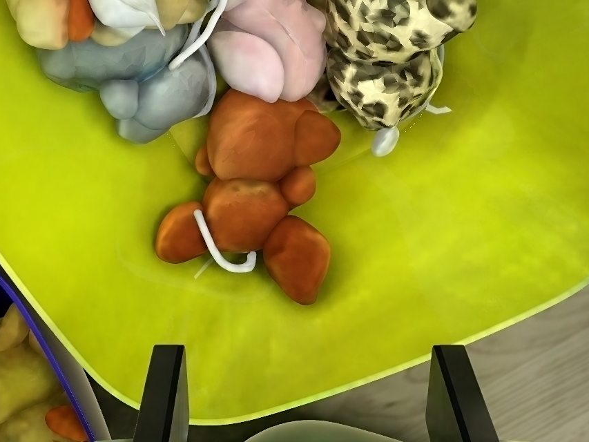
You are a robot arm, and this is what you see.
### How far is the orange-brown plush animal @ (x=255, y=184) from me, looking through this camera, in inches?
About 11.0 in from the camera.

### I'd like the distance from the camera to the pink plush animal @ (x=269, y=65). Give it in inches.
About 10.1 in.

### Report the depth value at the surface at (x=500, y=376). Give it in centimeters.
Somewhere near 36.4 cm.

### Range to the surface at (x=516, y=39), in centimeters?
26.1 cm or so.

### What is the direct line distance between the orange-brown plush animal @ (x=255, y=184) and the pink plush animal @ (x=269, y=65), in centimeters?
About 4.5 cm apart.

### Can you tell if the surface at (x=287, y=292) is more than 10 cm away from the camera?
yes

